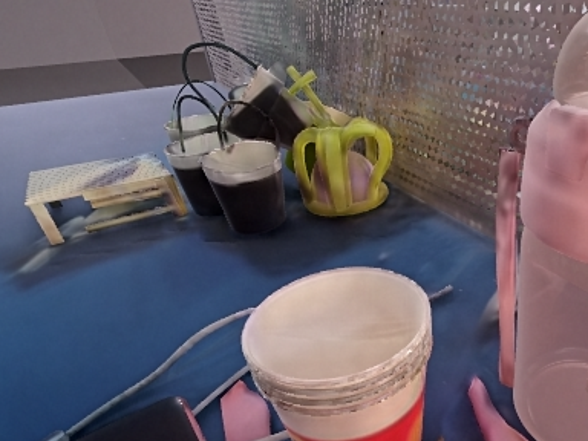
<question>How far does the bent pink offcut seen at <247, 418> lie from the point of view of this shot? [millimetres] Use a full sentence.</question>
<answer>From the lens, the bent pink offcut seen at <247, 418> is about 271 millimetres away.</answer>
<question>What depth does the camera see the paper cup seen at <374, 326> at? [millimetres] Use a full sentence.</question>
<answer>The paper cup seen at <374, 326> lies at roughly 224 millimetres from the camera.</answer>
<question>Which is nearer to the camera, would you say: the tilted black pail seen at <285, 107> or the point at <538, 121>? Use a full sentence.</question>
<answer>Comparing the tilted black pail seen at <285, 107> with the point at <538, 121>, the nearer to the camera is the point at <538, 121>.</answer>
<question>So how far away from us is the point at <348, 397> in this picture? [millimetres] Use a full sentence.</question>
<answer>The point at <348, 397> has a depth from the camera of 161 millimetres.</answer>
